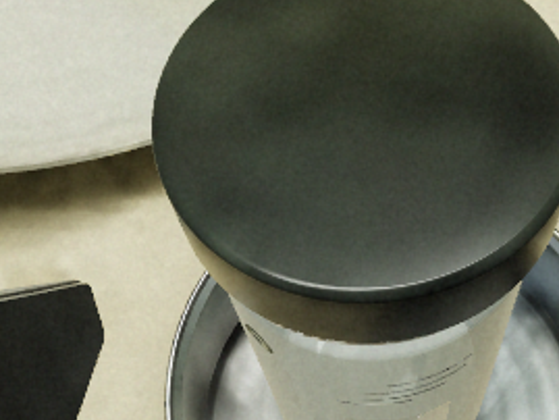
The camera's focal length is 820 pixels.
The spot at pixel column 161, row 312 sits eight inches from the camera.
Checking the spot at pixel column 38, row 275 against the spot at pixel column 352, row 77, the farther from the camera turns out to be the spot at pixel column 38, row 275.
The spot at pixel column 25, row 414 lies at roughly four inches from the camera.
